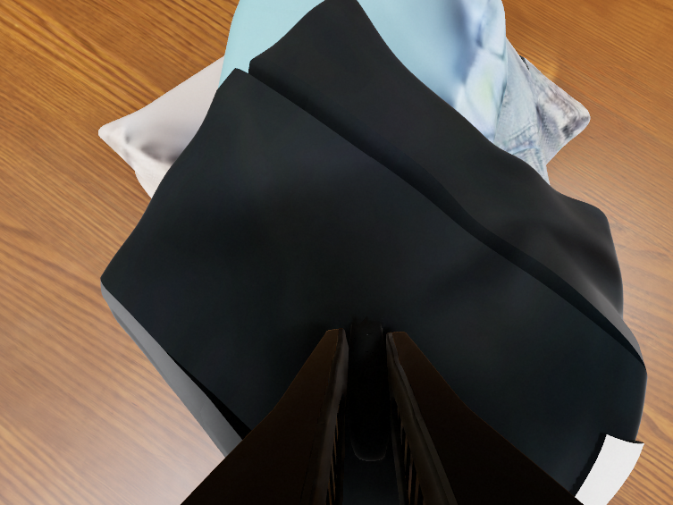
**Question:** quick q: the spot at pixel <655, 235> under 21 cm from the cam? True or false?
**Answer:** False

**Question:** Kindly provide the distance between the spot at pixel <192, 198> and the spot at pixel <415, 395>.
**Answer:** Approximately 9.3 cm

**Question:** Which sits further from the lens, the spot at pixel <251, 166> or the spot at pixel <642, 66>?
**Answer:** The spot at pixel <642, 66>

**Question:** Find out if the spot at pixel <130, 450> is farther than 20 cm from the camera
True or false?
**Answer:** True

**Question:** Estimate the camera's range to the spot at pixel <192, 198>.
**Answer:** Approximately 12.3 cm

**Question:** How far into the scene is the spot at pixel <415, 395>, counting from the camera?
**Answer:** Approximately 6.5 cm

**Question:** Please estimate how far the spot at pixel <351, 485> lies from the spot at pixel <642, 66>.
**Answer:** Approximately 42.0 cm

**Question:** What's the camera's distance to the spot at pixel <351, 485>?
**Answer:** Approximately 10.7 cm

